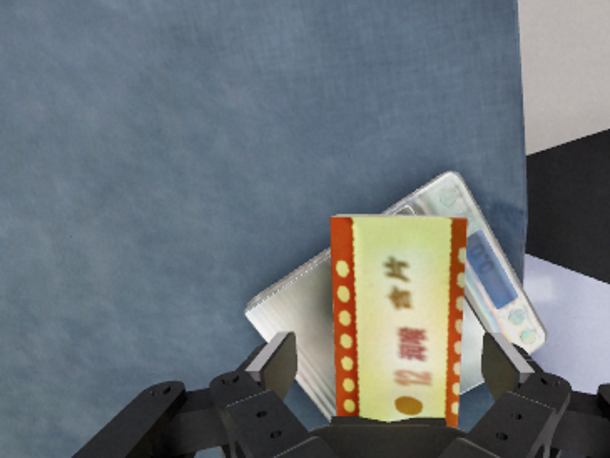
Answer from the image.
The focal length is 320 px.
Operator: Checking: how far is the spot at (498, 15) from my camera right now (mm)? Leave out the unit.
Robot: 141
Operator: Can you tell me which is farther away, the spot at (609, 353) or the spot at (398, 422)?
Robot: spot at (609, 353)
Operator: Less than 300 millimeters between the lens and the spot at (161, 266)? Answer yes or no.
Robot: yes
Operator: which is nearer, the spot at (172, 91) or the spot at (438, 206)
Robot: spot at (438, 206)
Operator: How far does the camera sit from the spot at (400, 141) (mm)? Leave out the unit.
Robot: 155
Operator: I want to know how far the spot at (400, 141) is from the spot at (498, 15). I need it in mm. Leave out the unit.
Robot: 66
